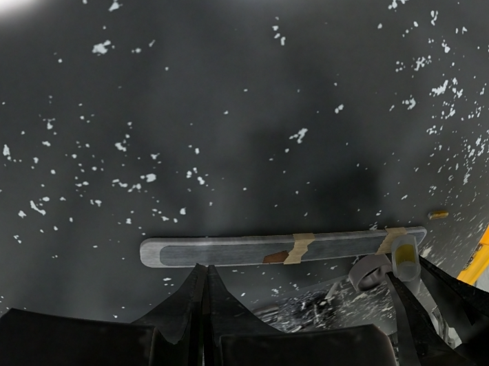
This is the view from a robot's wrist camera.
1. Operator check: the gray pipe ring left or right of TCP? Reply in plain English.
The gray pipe ring? right.
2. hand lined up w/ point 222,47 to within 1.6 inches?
No.
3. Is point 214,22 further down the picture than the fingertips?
No.
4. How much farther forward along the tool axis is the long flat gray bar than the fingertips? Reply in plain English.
It's 0.7 inches.
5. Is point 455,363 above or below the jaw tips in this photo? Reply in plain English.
Point 455,363 appears below the jaw tips in the photo.
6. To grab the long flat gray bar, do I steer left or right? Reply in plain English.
Right, as far as I can tell.
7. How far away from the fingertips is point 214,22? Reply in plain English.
That's about 4.1 inches.
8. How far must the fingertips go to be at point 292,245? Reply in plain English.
I estimate 2.1 inches.
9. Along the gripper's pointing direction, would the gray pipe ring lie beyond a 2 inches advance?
No.
